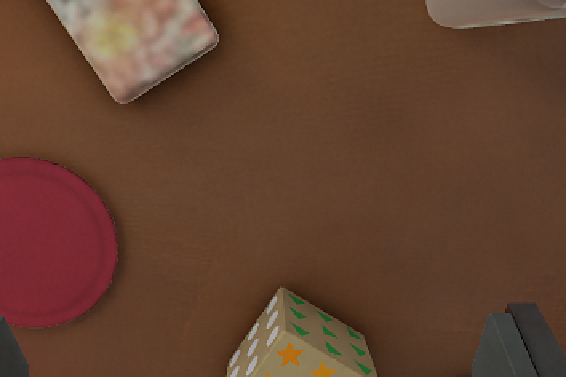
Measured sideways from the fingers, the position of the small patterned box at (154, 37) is 0.047 m to the left.
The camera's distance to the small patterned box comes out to 0.274 m.
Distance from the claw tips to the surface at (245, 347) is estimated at 0.226 m.
